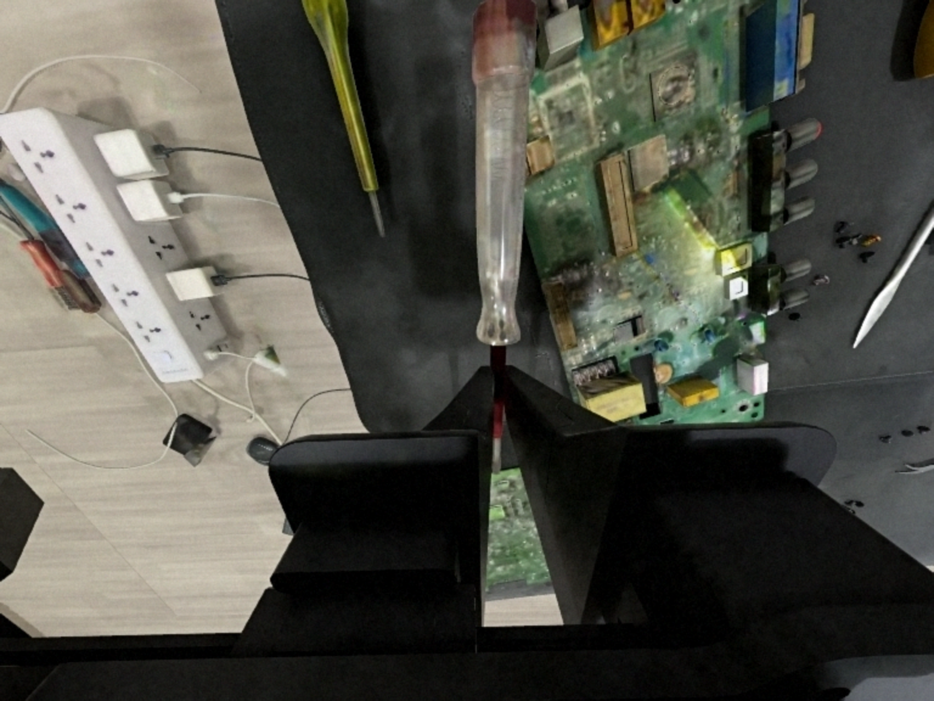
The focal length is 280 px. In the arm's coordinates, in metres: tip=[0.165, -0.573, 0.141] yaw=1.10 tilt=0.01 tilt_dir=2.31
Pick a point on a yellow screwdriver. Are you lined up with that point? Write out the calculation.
Yellow screwdriver: pixel (333, 11)
Spot straight below the gripper: (486, 339)
Gap right in the picture ≈ -0.050 m
Gap up in the picture ≈ 0.122 m
Picture right, in the arm's axes = (cos(yaw), sin(yaw)) = (cos(1.10), sin(1.10)) = (0.454, 0.891)
Picture up, in the arm's axes = (-sin(yaw), cos(yaw)) = (-0.891, 0.454)
Move = gap right * picture right + gap up * picture up = -0.050 * (0.454, 0.891) + 0.122 * (-0.891, 0.454) = (-0.131, 0.011) m
Target = tip + move = (0.165, -0.573) + (-0.131, 0.011) = (0.034, -0.562) m
Length of the move = sqrt((-0.131)^2 + 0.011^2) = 0.131 m
Lined up (within 0.02 m)? 0.131 >= 0.02, so no
